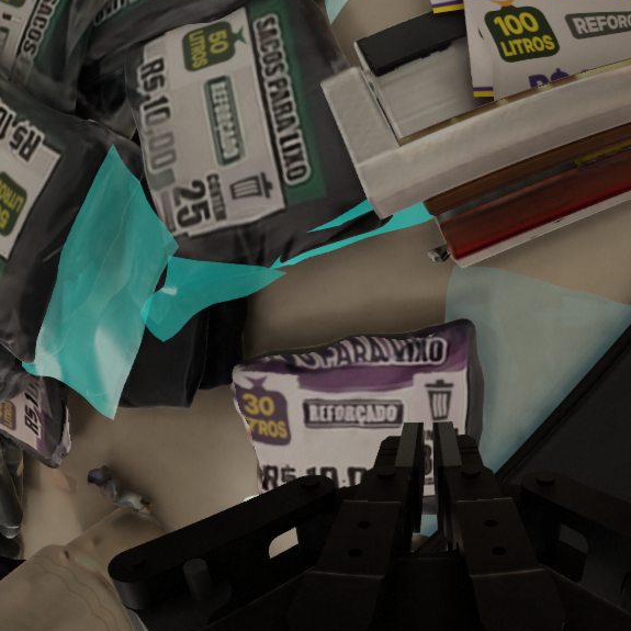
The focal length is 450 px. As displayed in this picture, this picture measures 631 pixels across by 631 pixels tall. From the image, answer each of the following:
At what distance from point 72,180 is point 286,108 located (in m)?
0.135

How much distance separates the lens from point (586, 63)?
0.163 metres

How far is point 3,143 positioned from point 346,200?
0.219 m

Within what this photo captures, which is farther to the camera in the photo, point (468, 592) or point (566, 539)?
point (566, 539)

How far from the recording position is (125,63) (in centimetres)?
24.9

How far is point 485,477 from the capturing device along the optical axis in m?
0.099

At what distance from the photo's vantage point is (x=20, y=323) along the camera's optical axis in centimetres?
25.5

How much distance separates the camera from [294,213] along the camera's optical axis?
0.797 ft

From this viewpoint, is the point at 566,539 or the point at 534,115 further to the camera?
the point at 566,539

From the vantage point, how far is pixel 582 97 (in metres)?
0.113

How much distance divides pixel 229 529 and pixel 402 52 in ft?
0.706

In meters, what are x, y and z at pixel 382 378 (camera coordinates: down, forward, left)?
(0.035, 0.248, -0.037)

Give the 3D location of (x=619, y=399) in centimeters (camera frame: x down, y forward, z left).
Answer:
(5.0, 22.2, -18.1)

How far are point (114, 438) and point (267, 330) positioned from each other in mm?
181

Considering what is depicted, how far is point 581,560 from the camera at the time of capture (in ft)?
0.275

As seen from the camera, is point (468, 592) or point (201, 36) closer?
point (468, 592)

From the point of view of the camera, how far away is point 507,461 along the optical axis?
259 millimetres
